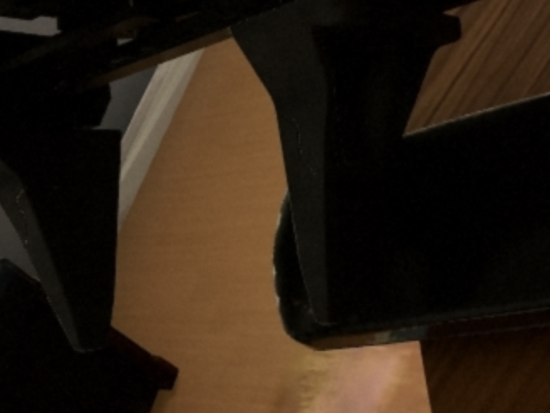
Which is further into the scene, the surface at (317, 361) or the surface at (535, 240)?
The surface at (317, 361).

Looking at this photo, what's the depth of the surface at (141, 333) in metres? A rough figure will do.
About 2.0 m.

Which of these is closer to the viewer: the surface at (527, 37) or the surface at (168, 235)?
The surface at (527, 37).

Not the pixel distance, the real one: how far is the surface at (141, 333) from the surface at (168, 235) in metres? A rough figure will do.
About 0.2 m.

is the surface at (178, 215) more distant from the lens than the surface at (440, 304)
Yes.

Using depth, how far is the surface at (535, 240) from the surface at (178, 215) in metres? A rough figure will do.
About 1.9 m.

